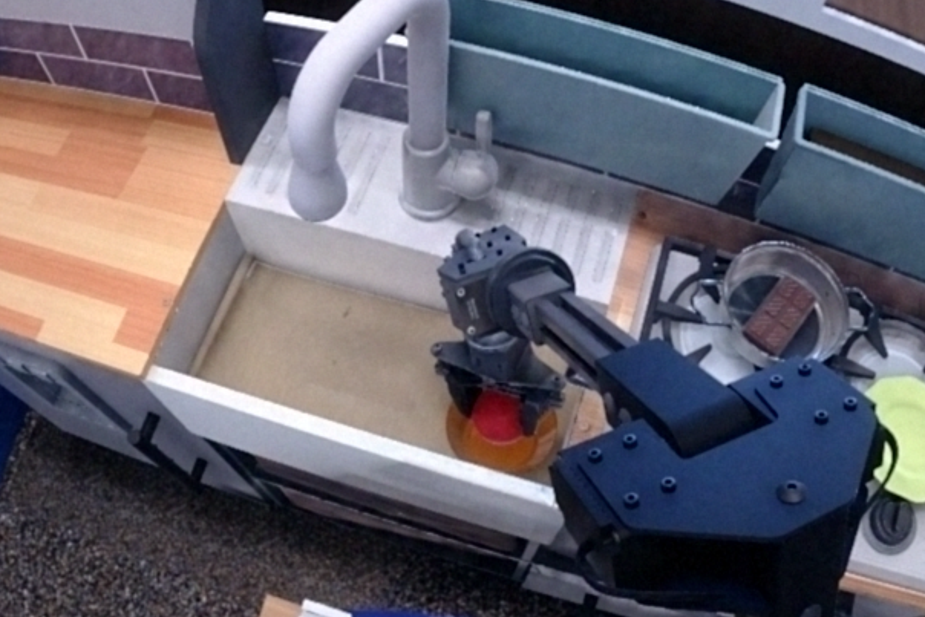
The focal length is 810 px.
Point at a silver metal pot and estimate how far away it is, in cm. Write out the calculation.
Pixel: (752, 268)
Opposite edges: (728, 267), (837, 349)
Size in the image = sqrt((837 - 728)**2 + (349 - 267)**2) = 136 px
Actual size ~ 9.7 cm
Depth = focal length * actual size / size in the image = 810 * 9.7 / 136 = 57.8 cm
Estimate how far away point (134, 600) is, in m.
1.008
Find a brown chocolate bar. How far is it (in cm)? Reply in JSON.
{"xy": [780, 320], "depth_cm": 56.3}
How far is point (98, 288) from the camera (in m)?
0.583
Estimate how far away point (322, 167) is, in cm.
41.6
